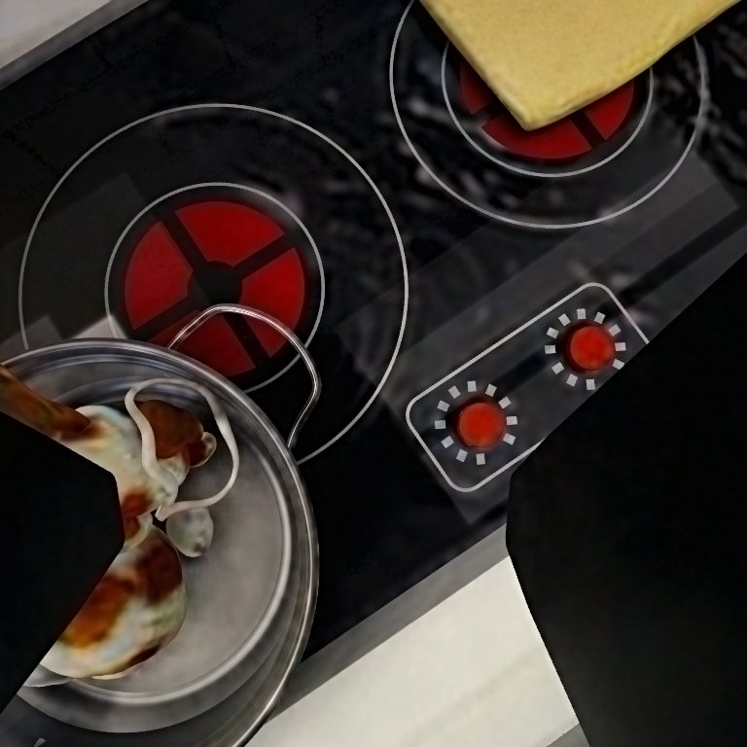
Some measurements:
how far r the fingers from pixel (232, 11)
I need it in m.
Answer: 0.156 m
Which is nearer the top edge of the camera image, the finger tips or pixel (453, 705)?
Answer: the finger tips
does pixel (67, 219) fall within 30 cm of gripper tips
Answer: yes
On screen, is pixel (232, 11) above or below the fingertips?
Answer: above
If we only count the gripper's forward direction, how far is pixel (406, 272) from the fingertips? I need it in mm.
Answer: 88 mm
